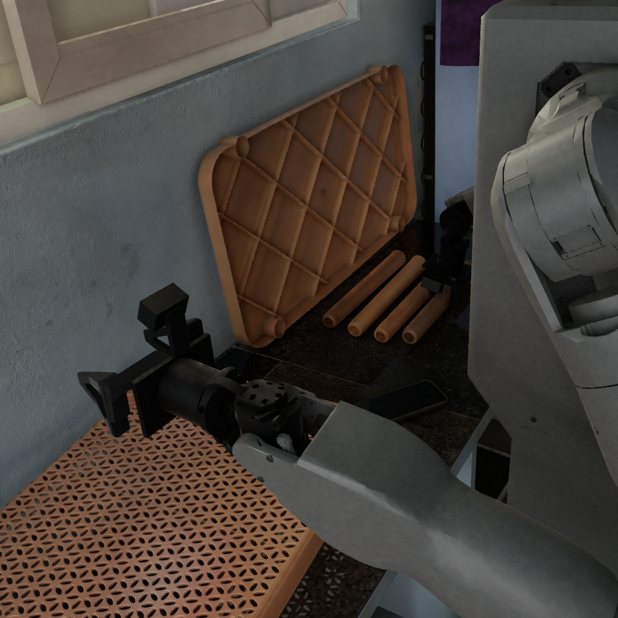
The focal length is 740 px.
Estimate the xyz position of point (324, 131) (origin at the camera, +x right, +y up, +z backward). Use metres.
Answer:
(0.038, 0.418, -1.739)

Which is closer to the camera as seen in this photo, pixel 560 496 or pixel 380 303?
pixel 560 496

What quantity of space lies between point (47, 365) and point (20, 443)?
0.430 ft

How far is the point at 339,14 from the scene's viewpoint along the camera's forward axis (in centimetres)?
177.6

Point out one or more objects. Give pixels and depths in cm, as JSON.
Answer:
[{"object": "orange-tan rectangular panel", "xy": [348, 178], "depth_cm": 186.2}, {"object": "black phone", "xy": [403, 397], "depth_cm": 140.5}, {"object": "window", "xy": [114, 56], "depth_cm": 120.4}]

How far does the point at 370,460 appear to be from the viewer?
0.621 metres

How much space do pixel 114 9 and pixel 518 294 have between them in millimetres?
868

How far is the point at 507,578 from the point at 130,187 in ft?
3.049

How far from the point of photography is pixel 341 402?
0.675 m

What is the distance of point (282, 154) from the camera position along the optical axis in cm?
160.3

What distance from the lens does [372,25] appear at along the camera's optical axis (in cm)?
185.9

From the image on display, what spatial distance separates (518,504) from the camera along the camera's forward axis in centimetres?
94.8

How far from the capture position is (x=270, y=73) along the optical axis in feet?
5.066

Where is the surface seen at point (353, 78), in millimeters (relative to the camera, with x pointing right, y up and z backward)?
(110, 571, -1832)

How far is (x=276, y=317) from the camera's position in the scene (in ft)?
5.490

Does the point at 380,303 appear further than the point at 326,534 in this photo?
Yes

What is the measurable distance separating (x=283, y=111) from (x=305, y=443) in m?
1.098
